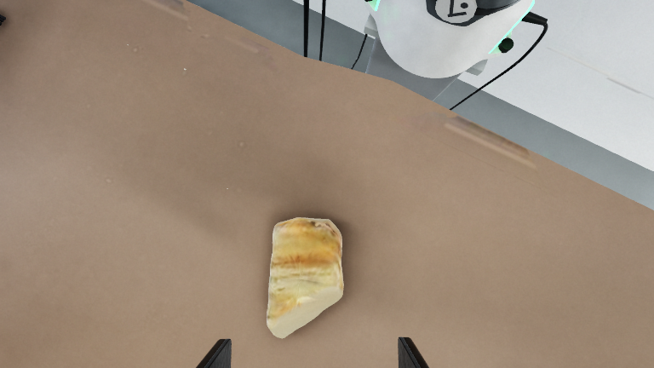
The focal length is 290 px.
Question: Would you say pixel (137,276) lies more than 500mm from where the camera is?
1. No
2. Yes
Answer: 1. No

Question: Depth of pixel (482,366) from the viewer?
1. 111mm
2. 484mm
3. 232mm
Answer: 3. 232mm

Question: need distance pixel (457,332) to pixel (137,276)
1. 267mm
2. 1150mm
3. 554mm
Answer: 1. 267mm

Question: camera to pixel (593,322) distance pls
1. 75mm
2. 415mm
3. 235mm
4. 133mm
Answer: 3. 235mm

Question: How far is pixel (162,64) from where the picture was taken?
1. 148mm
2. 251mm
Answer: 2. 251mm

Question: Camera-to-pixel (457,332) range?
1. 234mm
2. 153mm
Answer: 1. 234mm

